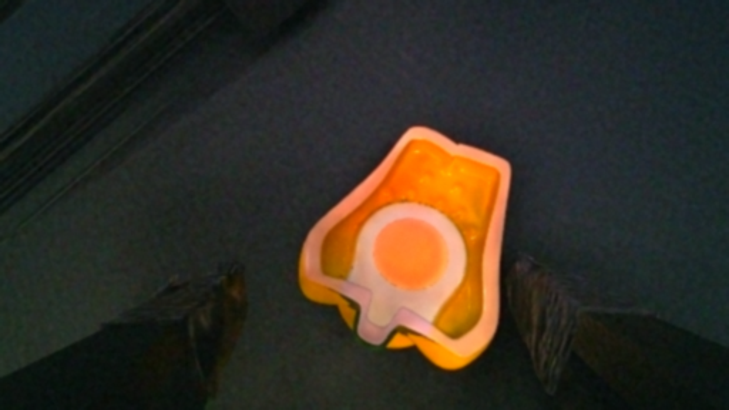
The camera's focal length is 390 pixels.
1. Tool tip moves 0.009 m along its heading. Still short of the spot at pixel (484, 157) afterwards? (yes/no)
Yes
2. With 0.18 m more along my pointing direction, would I still be short of the spot at pixel (3, 204)? (yes/no)
No
3. The spot at pixel (315, 29) — how far ahead of the fingertips along the approach axis? (in meters)
~0.104 m
4. I need to center on the spot at pixel (315, 29). Shift left or right?
Left
5. From the wrist camera view, is the spot at pixel (3, 204) on the gripper's left side? (yes/no)
Yes
